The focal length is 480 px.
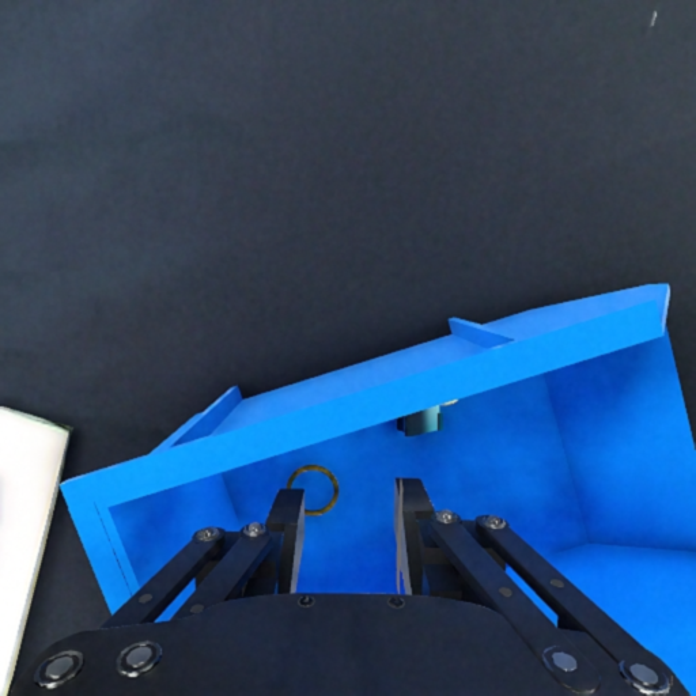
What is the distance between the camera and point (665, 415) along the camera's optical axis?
164 millimetres

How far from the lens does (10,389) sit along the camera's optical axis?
7.37 inches

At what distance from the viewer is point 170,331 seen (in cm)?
18.5

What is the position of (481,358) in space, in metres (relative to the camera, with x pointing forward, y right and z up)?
(0.108, 0.030, -0.002)

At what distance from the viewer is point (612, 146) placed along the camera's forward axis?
6.97 inches

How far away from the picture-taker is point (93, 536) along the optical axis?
112 millimetres

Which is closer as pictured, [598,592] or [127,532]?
[127,532]

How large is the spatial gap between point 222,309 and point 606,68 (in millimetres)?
167

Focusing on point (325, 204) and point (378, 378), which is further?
point (325, 204)

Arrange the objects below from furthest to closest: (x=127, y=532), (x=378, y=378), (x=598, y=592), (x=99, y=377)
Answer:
(x=99, y=377)
(x=598, y=592)
(x=378, y=378)
(x=127, y=532)

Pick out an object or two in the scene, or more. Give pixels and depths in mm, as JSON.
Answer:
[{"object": "dark yellow rubber band", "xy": [326, 509], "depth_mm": 188}]

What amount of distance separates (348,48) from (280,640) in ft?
0.60

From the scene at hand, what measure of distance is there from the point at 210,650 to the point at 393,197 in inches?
6.02

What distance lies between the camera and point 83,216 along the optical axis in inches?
7.05

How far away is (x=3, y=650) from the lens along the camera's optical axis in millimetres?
194

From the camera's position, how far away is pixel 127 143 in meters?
0.18

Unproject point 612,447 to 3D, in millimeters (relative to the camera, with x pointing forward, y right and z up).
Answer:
(177, 98, -37)

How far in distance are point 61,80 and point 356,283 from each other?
12.9cm
